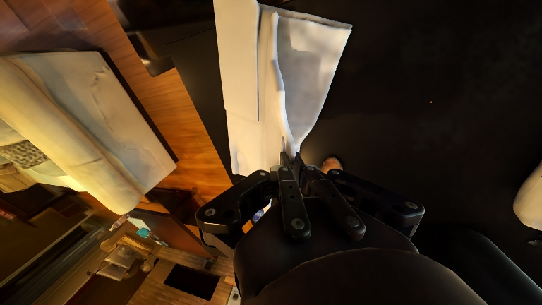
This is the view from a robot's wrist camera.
- Quick one: depth of point (113,18)?
- about 0.997 m
- Depth difference? the white towel at (283,52) vs. point (302,240).
- about 0.124 m
- Find the distance between point (371,255) and the camera.
- about 0.039 m
- Who's farther from the camera here, point (195,12) or point (539,188)?
- point (195,12)
- How far away from the viewer does point (272,262) sit?
- about 0.063 m
- What's the depth to point (290,61)?
- about 0.197 m
